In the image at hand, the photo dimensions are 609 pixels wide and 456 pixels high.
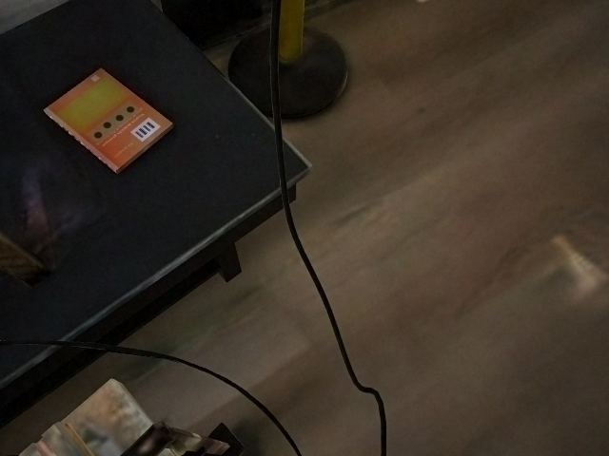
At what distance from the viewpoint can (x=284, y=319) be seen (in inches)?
46.65

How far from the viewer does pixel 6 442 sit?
3.477ft

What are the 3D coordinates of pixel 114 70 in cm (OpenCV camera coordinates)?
(-35.7, -29.6, 96.9)

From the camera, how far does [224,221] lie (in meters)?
0.84

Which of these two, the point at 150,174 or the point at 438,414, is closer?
the point at 150,174

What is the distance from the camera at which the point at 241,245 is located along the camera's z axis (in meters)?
1.26

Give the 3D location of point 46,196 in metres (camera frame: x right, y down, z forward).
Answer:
(-0.428, -0.053, 0.853)

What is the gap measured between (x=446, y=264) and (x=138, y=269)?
2.477 ft

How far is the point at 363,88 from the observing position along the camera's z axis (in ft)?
4.85

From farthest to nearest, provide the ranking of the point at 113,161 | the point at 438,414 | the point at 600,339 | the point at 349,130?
the point at 349,130, the point at 600,339, the point at 438,414, the point at 113,161

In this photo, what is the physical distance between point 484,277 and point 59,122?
3.205 ft

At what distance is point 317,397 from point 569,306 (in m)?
0.63

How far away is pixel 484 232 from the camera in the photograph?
4.245 ft

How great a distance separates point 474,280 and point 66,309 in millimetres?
896

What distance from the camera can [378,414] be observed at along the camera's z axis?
3.615ft

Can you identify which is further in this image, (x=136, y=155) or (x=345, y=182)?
(x=345, y=182)

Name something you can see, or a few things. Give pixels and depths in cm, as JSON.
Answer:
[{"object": "book", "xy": [99, 105], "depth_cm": 92.0}]

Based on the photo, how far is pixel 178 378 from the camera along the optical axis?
3.684ft
